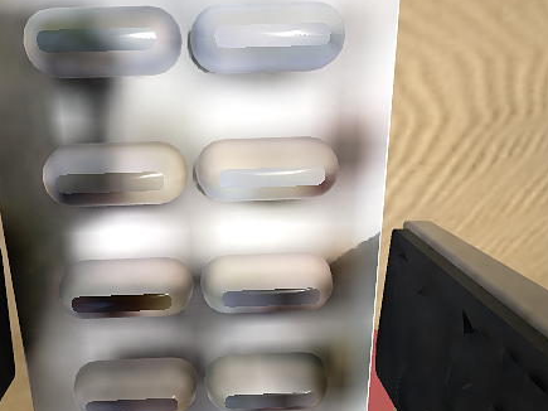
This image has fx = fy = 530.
Estimate how far the spot at pixel (13,56) lies from the spot at pixel (383,363) in the physical scene. In inches, please. Roughly is fine. Leave out the unit.
3
Let me know the depth of the spot at pixel (183,189). In inches, please. Roughly is fine. Leave out the unit.
3
Estimate the camera's range to the spot at pixel (383,363). In inches, please. Roughly is fine. Leave out the unit.
3
Checking: how far is the spot at pixel (13,56) from my camera right now in inches? Roughly is fine. Leave out the unit.
3
distance camera the spot at pixel (292,144)
In inches, please. Roughly is fine. Leave out the unit.
3
Give the 3D distance separating the spot at pixel (183,189) and the spot at pixel (255,30). In inches, please. Roughly is fine. Leave out the unit.
1
Let me know the depth of the spot at pixel (253,185). In inches, please. Roughly is fine. Leave out the unit.
3
